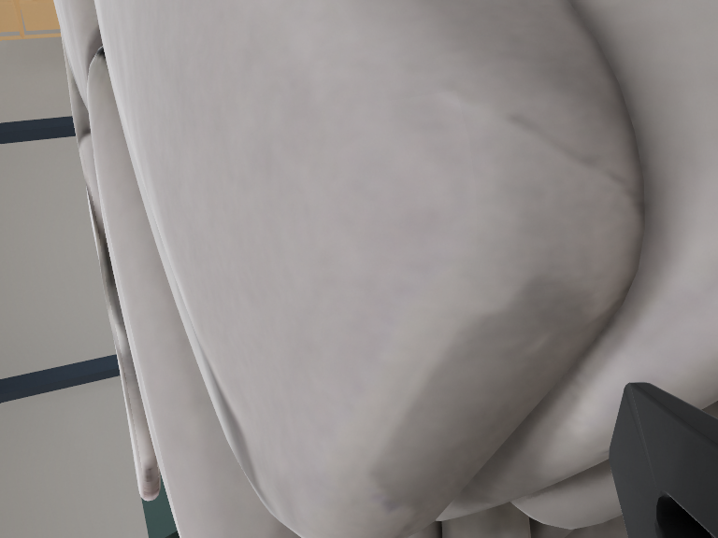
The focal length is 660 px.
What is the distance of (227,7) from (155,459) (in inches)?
23.19

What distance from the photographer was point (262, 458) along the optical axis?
0.220m

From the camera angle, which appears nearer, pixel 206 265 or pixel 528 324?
pixel 528 324

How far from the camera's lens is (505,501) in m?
0.248

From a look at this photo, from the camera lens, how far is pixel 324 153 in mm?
140

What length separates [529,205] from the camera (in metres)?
0.119

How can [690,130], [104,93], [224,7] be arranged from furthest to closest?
[104,93], [224,7], [690,130]

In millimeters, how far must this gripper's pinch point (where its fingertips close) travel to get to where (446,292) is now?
46

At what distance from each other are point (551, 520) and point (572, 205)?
204 millimetres

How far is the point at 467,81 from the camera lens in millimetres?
119

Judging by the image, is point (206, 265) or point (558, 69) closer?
point (558, 69)

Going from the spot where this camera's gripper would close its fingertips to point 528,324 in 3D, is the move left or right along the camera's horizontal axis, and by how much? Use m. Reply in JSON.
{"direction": "right", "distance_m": 0.041}

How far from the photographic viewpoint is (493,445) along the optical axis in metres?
0.182

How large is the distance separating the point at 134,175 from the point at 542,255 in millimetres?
335

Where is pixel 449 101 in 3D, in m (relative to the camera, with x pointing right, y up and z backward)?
(0.016, 0.030, -0.120)

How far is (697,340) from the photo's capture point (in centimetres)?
13.3

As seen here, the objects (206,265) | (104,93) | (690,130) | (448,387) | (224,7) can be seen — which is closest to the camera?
(690,130)

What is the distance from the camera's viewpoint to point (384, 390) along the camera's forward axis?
0.153 m

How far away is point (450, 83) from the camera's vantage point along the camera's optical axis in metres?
0.120

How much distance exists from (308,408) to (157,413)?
7.72 inches

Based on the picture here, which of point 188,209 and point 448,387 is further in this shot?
point 188,209

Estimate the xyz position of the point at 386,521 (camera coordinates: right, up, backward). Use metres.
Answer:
(0.009, -0.078, -0.205)

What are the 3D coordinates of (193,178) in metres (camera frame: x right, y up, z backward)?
(-0.053, 0.029, -0.215)

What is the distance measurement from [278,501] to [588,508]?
0.123 meters

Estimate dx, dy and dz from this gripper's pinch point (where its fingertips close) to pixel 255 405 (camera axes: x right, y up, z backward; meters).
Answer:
(-0.025, -0.022, -0.119)

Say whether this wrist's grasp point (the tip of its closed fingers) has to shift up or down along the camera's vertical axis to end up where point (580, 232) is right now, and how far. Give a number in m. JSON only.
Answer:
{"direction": "up", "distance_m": 0.029}

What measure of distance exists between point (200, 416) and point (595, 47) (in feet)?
0.875
